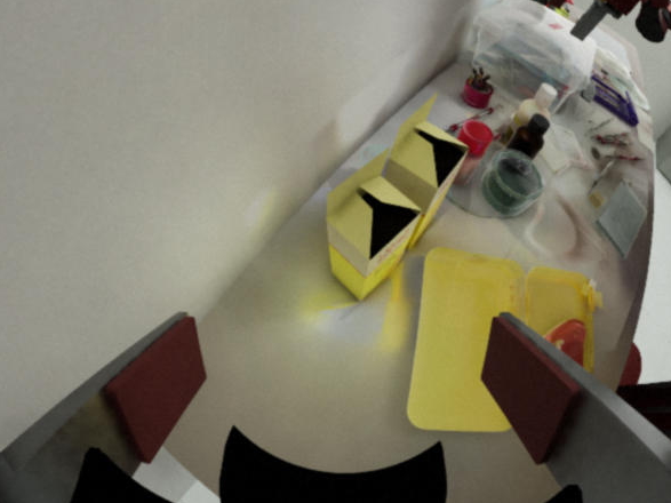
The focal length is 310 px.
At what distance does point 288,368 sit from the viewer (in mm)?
272

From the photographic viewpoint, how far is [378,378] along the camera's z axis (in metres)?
0.266

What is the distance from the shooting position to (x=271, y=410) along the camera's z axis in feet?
0.840

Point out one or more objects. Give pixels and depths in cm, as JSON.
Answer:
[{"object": "magenta round file holder", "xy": [468, 93], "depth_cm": 38.6}, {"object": "brown glass bottle", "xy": [532, 144], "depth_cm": 29.8}, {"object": "yellow carton", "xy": [383, 236], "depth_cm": 20.6}]

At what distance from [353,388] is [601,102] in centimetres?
73.8

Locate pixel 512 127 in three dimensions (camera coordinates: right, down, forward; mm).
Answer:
(241, -172, 347)

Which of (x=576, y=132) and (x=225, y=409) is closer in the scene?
(x=225, y=409)

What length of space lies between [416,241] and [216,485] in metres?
0.329

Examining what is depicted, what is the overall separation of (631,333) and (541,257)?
18.7 centimetres

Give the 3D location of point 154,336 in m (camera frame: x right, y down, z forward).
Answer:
(-0.048, 0.022, 0.070)

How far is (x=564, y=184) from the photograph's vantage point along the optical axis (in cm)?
34.6

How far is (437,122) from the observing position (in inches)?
15.15

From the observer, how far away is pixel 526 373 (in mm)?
62

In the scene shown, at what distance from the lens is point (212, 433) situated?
0.246 metres

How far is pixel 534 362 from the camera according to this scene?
59 mm

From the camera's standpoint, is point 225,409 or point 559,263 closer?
point 225,409

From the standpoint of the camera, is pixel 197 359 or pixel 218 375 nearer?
pixel 197 359

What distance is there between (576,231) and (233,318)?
1.422 ft
